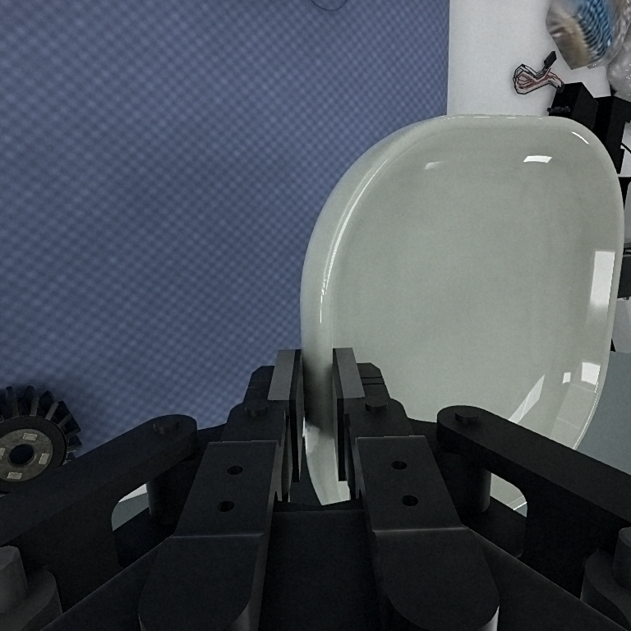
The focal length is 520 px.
Has the bundled wires at <536, 82> got more than 20 centimeters of space between it and the camera? True or false?
True.

Answer this for the image: the point at <102, 152> closer to the camera than the point at <358, 95>? True or false?
True.

The point at <23, 350> vs the point at <112, 594>, which is nearer the lens?
The point at <112, 594>.

How much distance separates the camera from the point at <595, 624>?
About 6.1 centimeters.

The point at <112, 505> is how far from the camera?
About 9.1 centimeters.

